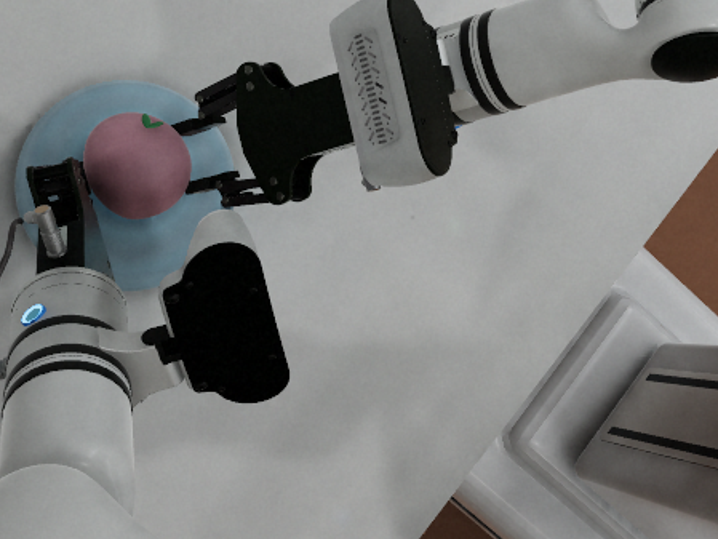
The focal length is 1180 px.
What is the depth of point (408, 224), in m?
0.90
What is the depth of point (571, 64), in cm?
63.0
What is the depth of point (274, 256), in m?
0.87
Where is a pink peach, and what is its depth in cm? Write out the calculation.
Location: (143, 183)
Edge pixels: (112, 115), (161, 212)
Apparent size = sqrt((161 - 112)^2 + (212 - 115)^2) = 109 px
Physical size: about 6.7 cm
Distance = focal length * physical size / apparent size = 1180 * 6.7 / 109 = 72.5 cm
